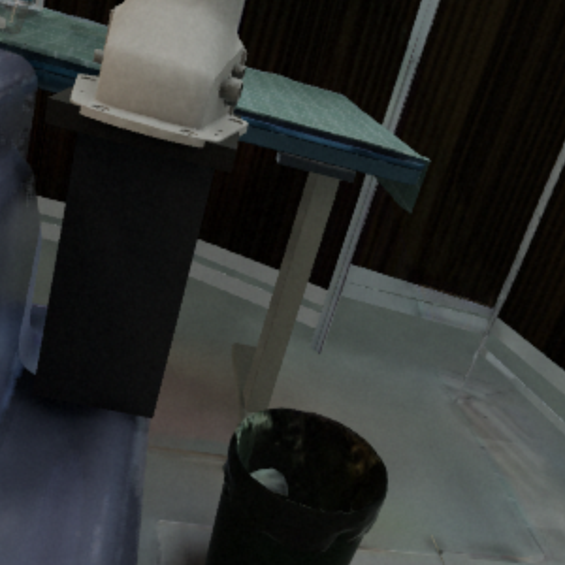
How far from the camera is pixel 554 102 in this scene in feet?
5.42

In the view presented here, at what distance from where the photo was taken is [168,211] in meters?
0.72

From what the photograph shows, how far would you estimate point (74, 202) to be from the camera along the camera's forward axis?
71.2 cm

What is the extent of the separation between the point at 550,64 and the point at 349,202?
0.62 metres

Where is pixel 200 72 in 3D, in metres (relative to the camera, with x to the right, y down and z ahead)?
(-0.074, -0.193, 0.621)

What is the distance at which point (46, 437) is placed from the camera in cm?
76.8

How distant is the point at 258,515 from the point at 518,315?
1.10m

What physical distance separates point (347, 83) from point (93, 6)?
70.9cm

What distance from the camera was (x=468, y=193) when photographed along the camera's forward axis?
1766 mm

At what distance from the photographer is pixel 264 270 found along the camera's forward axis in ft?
6.58

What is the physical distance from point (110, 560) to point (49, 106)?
0.41m

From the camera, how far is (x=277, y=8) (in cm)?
179.1

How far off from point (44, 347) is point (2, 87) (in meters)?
0.30

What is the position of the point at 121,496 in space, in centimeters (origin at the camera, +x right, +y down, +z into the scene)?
(-16.2, 21.7, 69.9)

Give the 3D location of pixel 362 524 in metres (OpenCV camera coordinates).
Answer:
(0.109, 0.326, 0.911)

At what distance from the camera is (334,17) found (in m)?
1.75

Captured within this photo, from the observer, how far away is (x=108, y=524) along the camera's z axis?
2.141 ft
